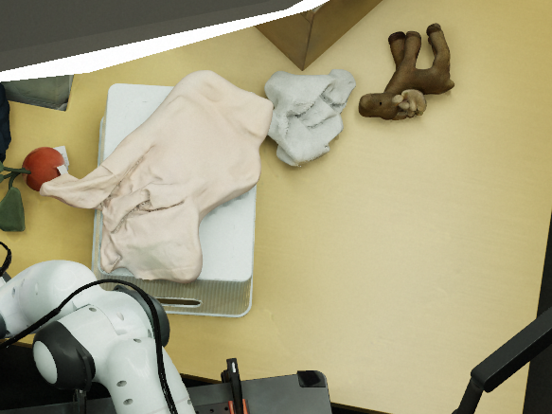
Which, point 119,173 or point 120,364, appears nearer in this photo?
point 120,364

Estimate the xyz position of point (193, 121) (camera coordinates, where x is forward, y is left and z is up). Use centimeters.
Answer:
(438.4, 14.3, 14.8)

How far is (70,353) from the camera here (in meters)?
3.782

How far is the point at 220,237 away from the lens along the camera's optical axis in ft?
14.438

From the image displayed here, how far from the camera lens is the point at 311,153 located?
15.118 ft

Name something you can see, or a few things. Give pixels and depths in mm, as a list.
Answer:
- red plush [51,162]: 4514 mm
- light pink cloth [175,162]: 4346 mm
- white towel [296,137]: 4614 mm
- brown plush moose [410,99]: 4646 mm

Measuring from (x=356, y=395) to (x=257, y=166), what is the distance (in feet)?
1.474

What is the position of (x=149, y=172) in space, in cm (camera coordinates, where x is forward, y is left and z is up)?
(434.8, 21.8, 5.9)

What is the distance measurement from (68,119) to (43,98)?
6.2 cm

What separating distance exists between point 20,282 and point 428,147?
1018mm

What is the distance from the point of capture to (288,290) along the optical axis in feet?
14.918

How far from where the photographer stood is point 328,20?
456.5 cm

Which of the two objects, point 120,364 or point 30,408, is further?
point 30,408

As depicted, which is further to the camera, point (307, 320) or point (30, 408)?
point (307, 320)

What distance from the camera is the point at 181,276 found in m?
4.317

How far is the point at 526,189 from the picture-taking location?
183.49 inches

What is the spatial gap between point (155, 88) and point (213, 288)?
0.376m

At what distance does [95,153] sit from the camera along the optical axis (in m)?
4.609
